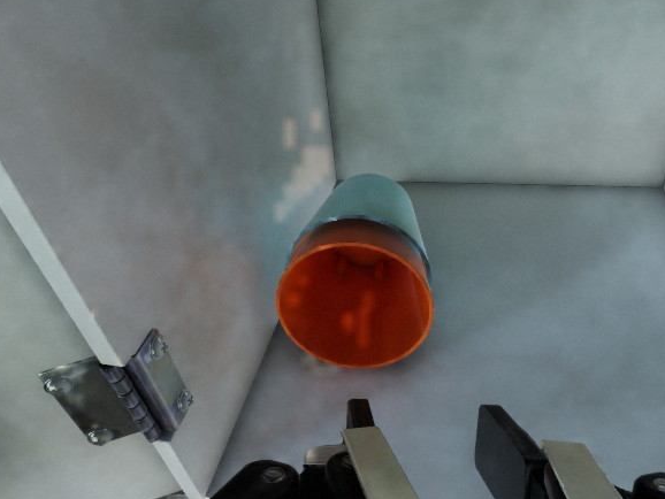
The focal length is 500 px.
<question>Looking at this photo, what's the depth of the point at (558, 419) (inches)?</question>
<answer>9.1</answer>
<question>depth check: the point at (170, 122) beyond the point at (23, 38)?</question>
<answer>Yep</answer>
<question>Please tell me whether the light blue cup at (391, 204) or the point at (20, 497) is farther from the camera.</question>
<answer>light blue cup at (391, 204)</answer>
<question>Could you check which is nearer to the camera, the point at (591, 412) or the point at (375, 454)?</question>
<answer>point at (375, 454)</answer>
<question>i need the depth for the point at (307, 470)
Measure in inches.</question>
<answer>4.7</answer>
